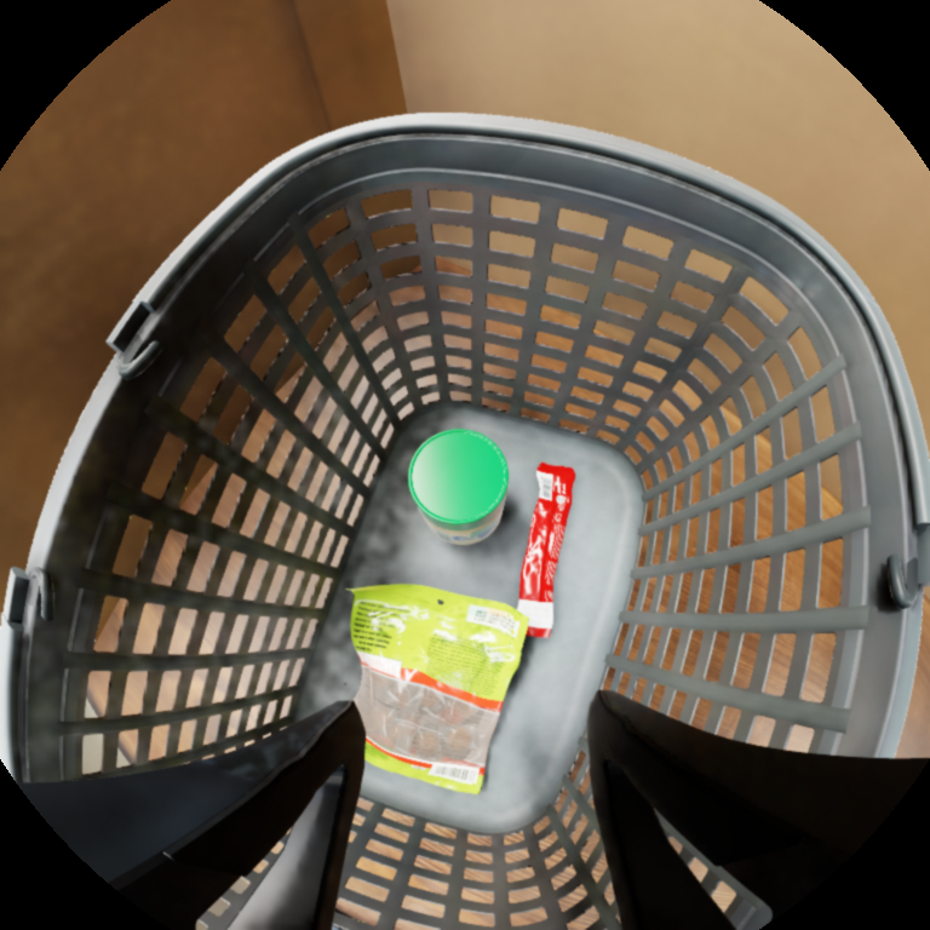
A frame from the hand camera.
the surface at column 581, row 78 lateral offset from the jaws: 9.2 cm to the right
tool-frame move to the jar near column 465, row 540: 0.1 cm to the left, 1.5 cm down, 21.8 cm forward
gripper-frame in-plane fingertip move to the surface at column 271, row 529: 19.7 cm to the left, 2.6 cm down
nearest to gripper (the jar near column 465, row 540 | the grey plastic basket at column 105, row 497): the grey plastic basket
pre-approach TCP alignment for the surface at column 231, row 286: 10.0 cm to the left, 12.6 cm up
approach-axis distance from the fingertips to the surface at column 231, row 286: 6.8 cm
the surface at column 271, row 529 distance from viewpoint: 34.6 cm
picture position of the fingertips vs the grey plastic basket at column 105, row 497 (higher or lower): lower
